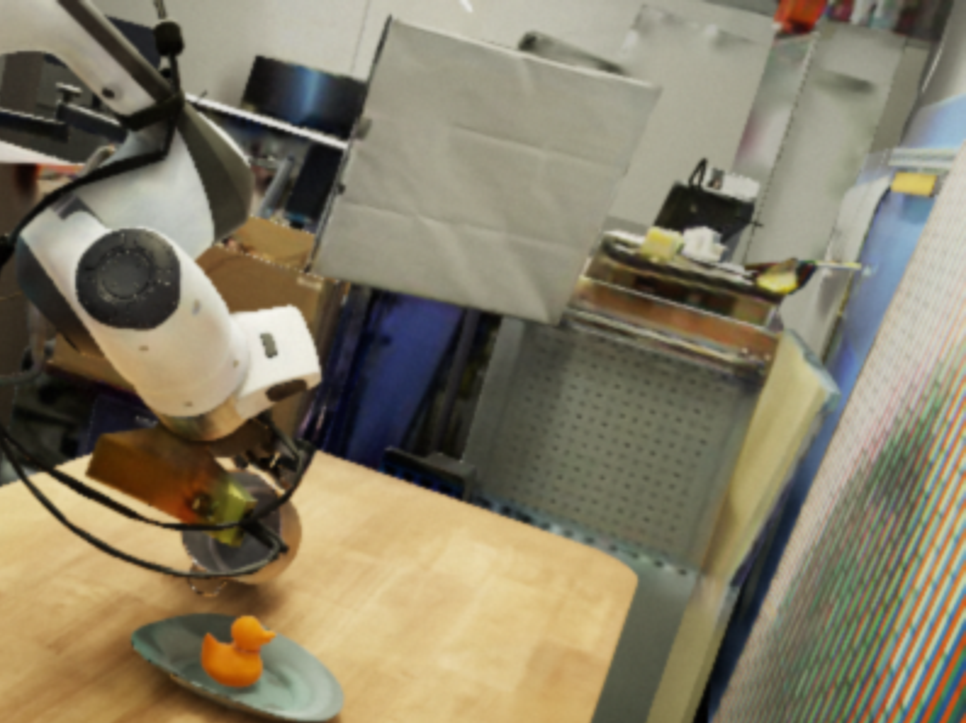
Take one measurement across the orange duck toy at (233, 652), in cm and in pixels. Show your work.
Physical size ≈ 5.2 cm
Edge pixels: (224, 683), (246, 616)
Size in the image = √((246 - 224)² + (683 - 616)²) = 71 px
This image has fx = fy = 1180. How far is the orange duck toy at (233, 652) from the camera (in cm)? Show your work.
Distance from the camera = focal length · physical size / size in the image = 1180 · 5.2 / 71 = 86.4 cm
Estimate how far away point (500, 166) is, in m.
2.240
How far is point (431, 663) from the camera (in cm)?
102.6
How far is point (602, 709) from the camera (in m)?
2.598
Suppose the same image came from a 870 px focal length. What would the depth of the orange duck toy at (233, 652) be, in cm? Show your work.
Distance from the camera = focal length · physical size / size in the image = 870 · 5.2 / 71 = 63.7 cm
